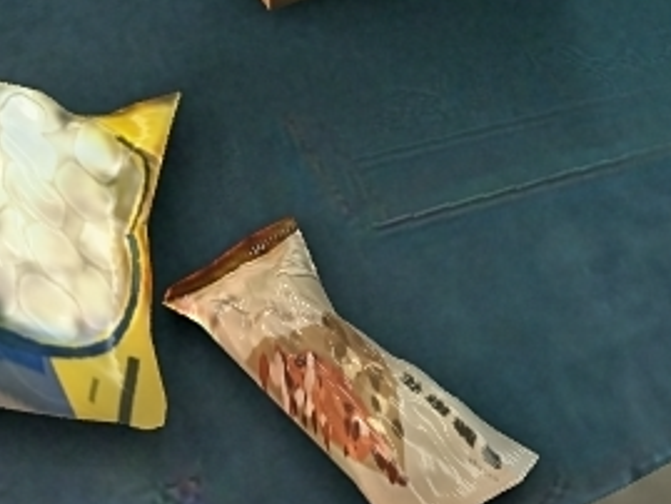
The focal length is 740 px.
Is it the case that the spot at x=285, y=135 is closer to the camera than the spot at x=33, y=340?
=> No.
please estimate depth for the spot at x=525, y=58
No need to be exact.
=> About 16 inches.
How much distance lies between the spot at x=535, y=268 and the spot at x=33, y=340, point to point? No need to be exact.
=> About 10 inches.
Estimate how far from the lens the spot at x=545, y=467 is. No need to be exact.
=> About 13 inches.
Estimate depth: the spot at x=535, y=268. No need to be exact.
=> About 14 inches.
Is distance camera to the spot at x=395, y=48 smaller than 40 inches?
=> Yes.
Checking: how far is the spot at x=644, y=385 from my camera right now? No need to be exact.
=> About 13 inches.
